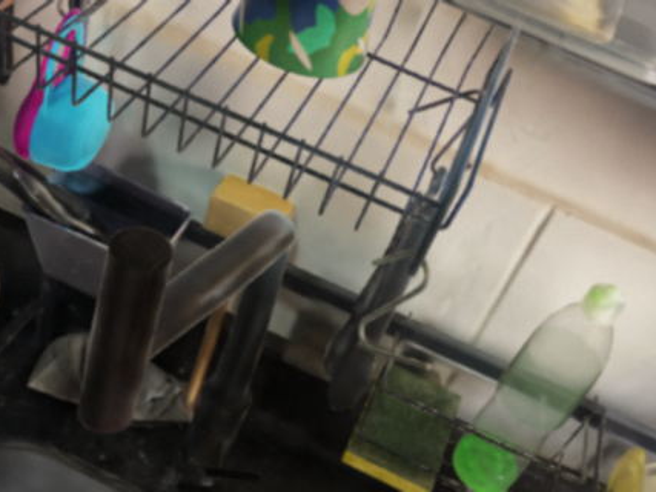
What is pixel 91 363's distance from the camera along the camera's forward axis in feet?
1.599

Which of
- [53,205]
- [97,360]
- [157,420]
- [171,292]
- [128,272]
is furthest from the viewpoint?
[157,420]

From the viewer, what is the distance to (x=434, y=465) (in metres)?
0.706

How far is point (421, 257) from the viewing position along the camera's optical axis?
409mm

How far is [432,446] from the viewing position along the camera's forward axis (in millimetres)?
719

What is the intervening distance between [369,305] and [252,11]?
268mm

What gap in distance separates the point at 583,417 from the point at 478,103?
30.9cm

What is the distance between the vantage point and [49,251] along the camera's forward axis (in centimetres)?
72.4

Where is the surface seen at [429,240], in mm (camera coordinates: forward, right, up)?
(401, 47, 2)

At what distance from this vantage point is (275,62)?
1.664ft

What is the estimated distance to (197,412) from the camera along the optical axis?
2.552 ft

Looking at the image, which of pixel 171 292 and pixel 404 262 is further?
pixel 404 262

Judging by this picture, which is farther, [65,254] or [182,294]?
[65,254]

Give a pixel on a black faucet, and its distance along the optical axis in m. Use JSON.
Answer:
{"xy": [140, 319], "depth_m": 0.462}

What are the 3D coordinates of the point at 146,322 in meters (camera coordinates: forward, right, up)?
(0.467, -0.096, -0.040)

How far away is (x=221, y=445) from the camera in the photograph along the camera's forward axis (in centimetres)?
77.6

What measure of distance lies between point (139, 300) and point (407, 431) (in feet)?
1.117

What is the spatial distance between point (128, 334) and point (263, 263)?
14.7 centimetres
